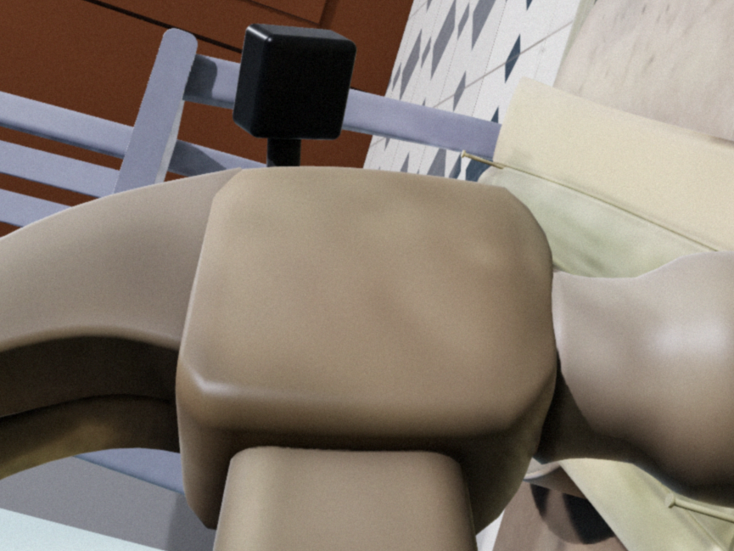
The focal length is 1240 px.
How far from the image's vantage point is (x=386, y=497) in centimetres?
11.9

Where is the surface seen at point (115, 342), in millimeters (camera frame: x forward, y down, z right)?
(128, 7, -26)

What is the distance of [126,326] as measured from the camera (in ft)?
0.416

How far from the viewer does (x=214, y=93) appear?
130.8 cm

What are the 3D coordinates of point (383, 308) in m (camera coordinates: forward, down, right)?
(0.127, 0.003, 0.002)

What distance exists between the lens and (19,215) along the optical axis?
1.639m

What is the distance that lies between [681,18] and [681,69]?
20mm

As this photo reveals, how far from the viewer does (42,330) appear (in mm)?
126

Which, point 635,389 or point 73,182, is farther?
point 73,182

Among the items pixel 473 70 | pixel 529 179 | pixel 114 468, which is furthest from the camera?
pixel 473 70

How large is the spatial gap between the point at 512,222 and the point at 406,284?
15 millimetres

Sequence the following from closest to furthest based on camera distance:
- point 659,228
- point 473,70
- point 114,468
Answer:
point 659,228 < point 114,468 < point 473,70

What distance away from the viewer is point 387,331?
0.411 feet

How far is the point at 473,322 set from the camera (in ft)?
0.416

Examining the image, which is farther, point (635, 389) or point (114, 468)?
point (114, 468)

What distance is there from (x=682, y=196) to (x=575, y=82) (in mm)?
149

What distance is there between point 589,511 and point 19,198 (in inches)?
54.60

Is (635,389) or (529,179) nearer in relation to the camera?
(635,389)

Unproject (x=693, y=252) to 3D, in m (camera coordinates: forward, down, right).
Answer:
(0.266, -0.005, 0.070)

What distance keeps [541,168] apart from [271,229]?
25.3 centimetres

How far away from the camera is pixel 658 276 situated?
0.137 meters

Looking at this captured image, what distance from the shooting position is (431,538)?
0.378ft

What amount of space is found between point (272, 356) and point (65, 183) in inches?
61.83
